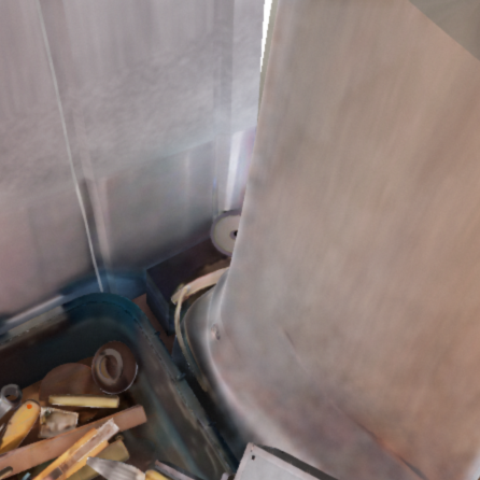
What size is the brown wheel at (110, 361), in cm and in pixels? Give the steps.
Actual size ≈ 7.0 cm
Edges: (102, 345), (125, 390)
Size in pixels = √((125 − 102)² + (390 − 345)²) = 51 px
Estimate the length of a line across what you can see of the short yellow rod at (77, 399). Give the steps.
Actual size ≈ 9.3 cm
Edges: (49, 398), (119, 401)
Size in pixels = √((119 − 49)² + (401 − 398)²) = 70 px
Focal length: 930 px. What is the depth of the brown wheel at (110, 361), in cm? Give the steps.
Depth = focal length × actual size / size in pixels = 930 × 7.0 / 51 = 127.6 cm
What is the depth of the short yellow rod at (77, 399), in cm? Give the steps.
Depth = focal length × actual size / size in pixels = 930 × 9.3 / 70 = 123.6 cm
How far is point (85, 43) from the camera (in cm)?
87.4
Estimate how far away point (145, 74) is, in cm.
95.7
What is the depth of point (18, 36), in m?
0.82
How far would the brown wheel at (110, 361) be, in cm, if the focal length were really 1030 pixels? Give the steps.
Depth = focal length × actual size / size in pixels = 1030 × 7.0 / 51 = 141.4 cm
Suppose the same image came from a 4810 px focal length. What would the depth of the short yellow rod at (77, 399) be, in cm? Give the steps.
Depth = focal length × actual size / size in pixels = 4810 × 9.3 / 70 = 639.0 cm
